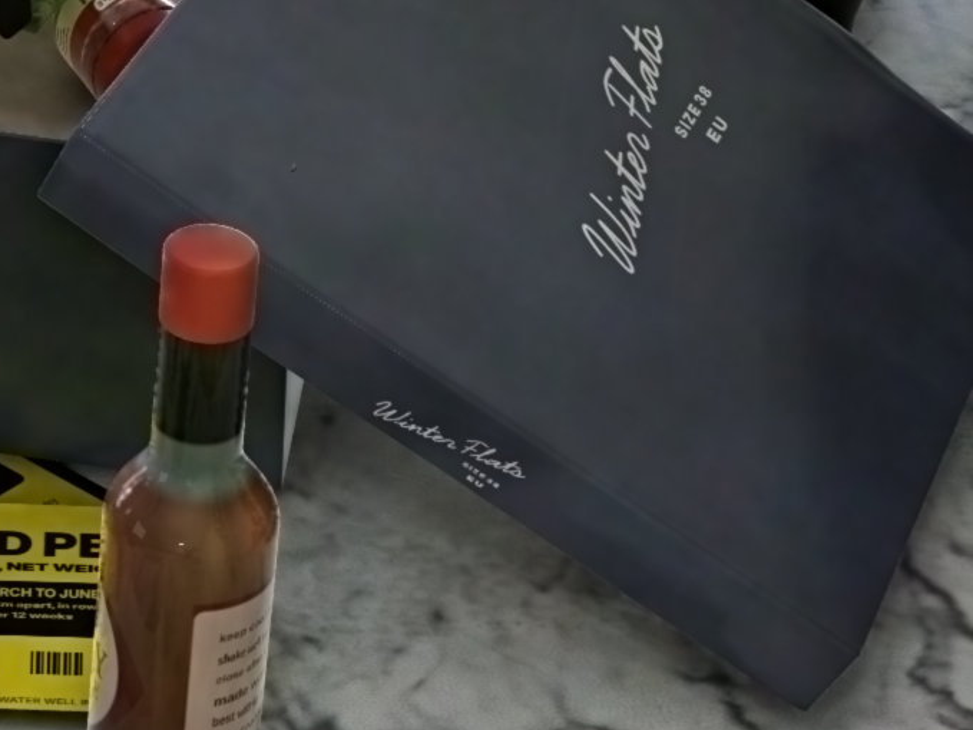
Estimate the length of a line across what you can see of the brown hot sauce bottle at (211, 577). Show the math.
Physical span ≈ 4.8 cm
Edges: (99, 568), (273, 583)
Span in pixels = √((273 − 99)² + (583 − 568)²) = 175 px
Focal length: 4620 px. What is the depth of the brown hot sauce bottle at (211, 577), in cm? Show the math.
Distance from the camera = focal length × physical span ÷ span in pixels = 4620 × 4.8 ÷ 175 = 126.7 cm
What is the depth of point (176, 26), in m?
1.384
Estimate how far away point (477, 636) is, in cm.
138.3
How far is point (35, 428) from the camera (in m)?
1.430
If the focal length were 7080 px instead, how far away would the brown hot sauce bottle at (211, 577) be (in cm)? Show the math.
Distance from the camera = focal length × physical span ÷ span in pixels = 7080 × 4.8 ÷ 175 = 194.2 cm
